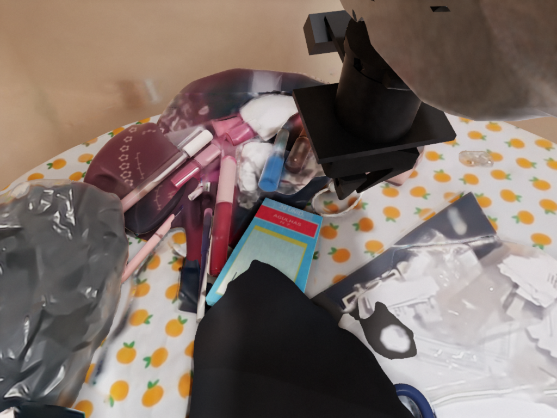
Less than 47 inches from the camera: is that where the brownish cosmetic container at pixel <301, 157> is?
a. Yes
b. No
a

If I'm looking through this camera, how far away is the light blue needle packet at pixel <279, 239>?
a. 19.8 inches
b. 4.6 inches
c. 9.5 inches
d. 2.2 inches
a

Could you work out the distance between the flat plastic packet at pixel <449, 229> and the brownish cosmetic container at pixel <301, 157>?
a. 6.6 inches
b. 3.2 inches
a

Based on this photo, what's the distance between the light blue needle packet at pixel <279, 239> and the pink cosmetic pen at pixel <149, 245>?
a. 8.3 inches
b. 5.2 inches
b

